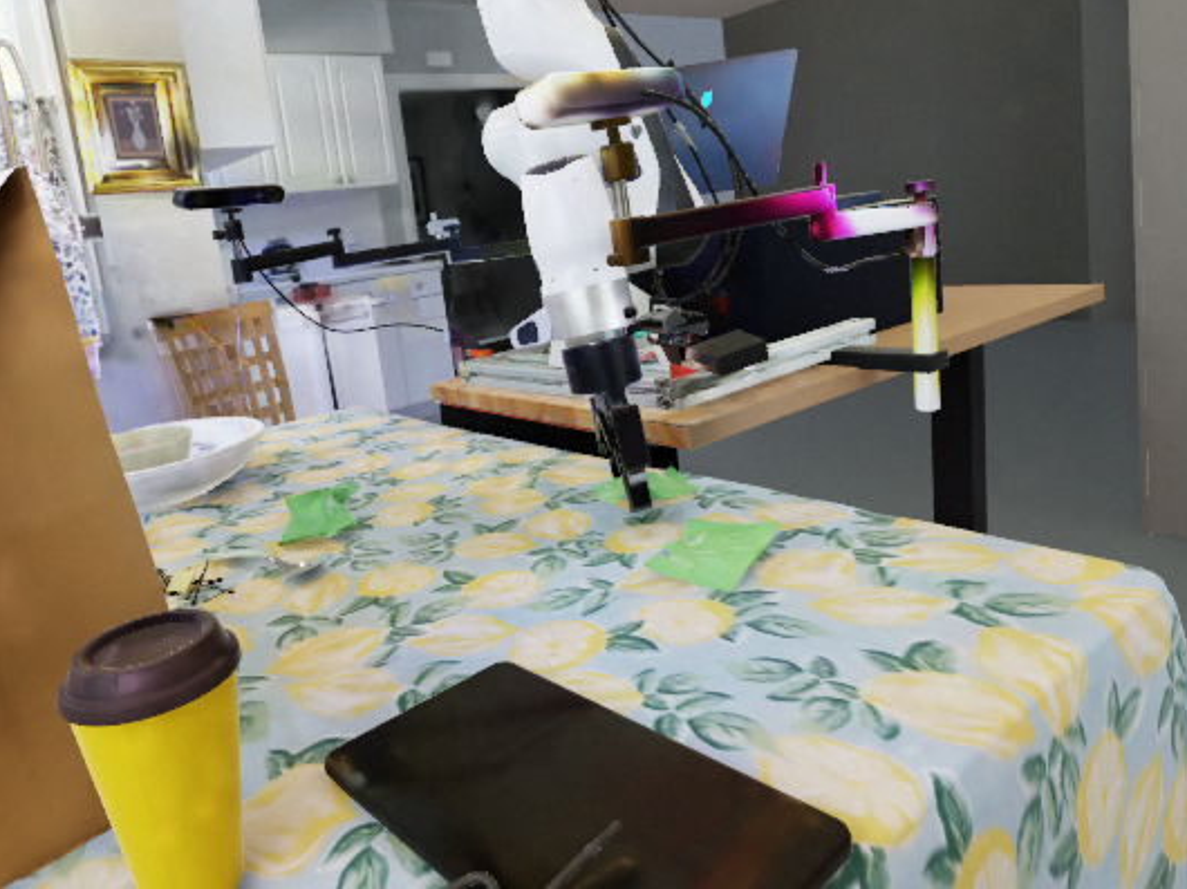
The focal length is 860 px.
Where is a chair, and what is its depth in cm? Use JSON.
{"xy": [222, 334], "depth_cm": 213.9}
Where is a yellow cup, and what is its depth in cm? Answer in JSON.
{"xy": [180, 818], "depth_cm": 40.5}
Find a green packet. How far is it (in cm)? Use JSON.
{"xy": [711, 558], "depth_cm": 72.1}
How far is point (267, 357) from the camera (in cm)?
219.0
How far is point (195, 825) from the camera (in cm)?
41.0
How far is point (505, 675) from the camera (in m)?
0.586
